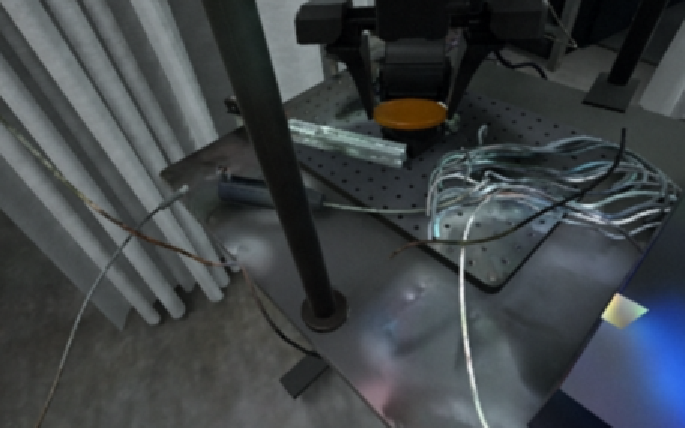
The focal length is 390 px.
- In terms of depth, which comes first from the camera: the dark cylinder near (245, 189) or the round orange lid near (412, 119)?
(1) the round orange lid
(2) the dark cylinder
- (1) the round orange lid
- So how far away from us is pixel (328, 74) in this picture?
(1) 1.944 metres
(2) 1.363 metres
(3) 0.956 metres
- (2) 1.363 metres
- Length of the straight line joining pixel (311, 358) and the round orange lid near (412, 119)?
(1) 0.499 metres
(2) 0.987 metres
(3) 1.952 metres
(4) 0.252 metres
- (2) 0.987 metres
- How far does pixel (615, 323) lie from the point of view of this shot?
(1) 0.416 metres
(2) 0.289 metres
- (2) 0.289 metres
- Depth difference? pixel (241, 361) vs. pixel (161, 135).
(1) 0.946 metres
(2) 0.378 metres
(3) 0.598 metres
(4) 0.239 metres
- (4) 0.239 metres
